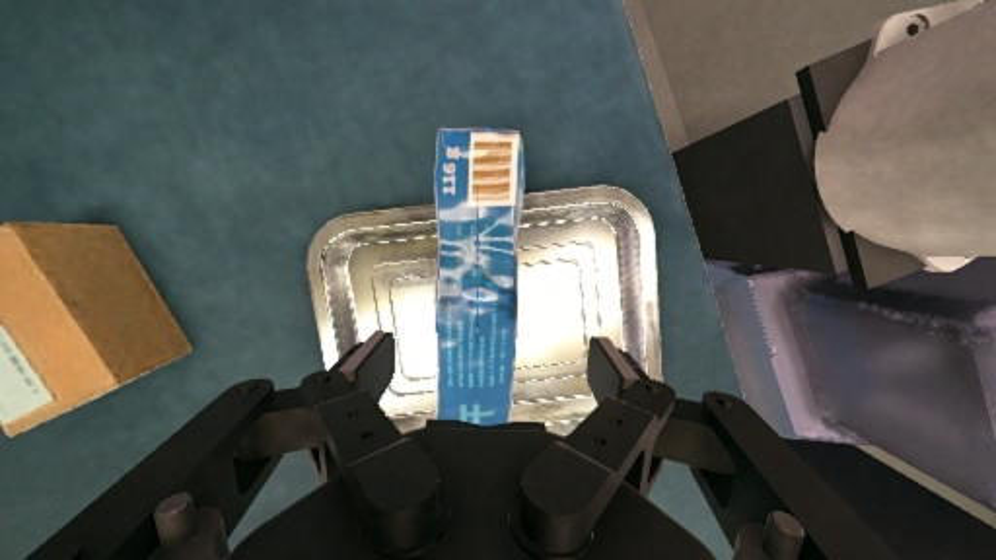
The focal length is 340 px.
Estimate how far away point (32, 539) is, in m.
0.29
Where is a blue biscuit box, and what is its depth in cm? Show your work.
Pixel: (467, 335)
Edges: (435, 277), (516, 277)
Apparent span = 516 − 435 = 81 px
True span ≈ 4.8 cm
Distance from the camera = focal length × true span ÷ apparent span = 340 × 4.8 ÷ 81 = 20.1 cm
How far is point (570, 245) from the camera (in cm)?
25.5
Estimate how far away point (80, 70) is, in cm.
24.0
